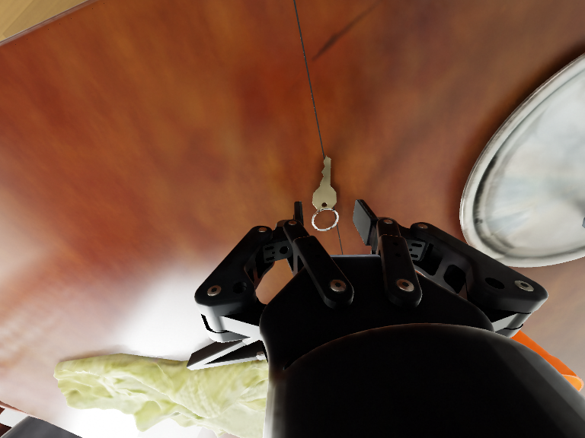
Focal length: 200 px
The z-distance from the camera to point [569, 33] is 123 millimeters.
Of the two, point [468, 16] and point [34, 195], the one nearest the camera is point [468, 16].
Point [307, 334] has a depth from the camera of 64 millimeters.
Checking point [7, 271] against point [294, 157], the one with less depth is point [294, 157].
Point [142, 155] has a depth from the camera of 160 millimeters.
